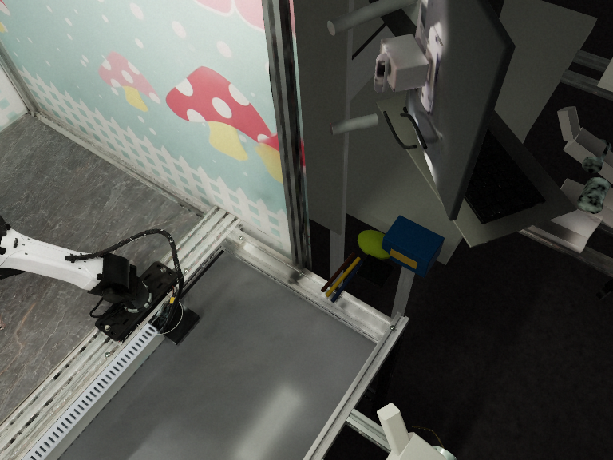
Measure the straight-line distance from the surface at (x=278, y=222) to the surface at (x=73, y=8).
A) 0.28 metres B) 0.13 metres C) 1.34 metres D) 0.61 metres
D
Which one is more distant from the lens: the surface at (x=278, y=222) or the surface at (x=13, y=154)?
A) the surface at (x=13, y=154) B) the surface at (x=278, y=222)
A
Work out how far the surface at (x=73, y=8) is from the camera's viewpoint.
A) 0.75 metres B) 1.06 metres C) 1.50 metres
B
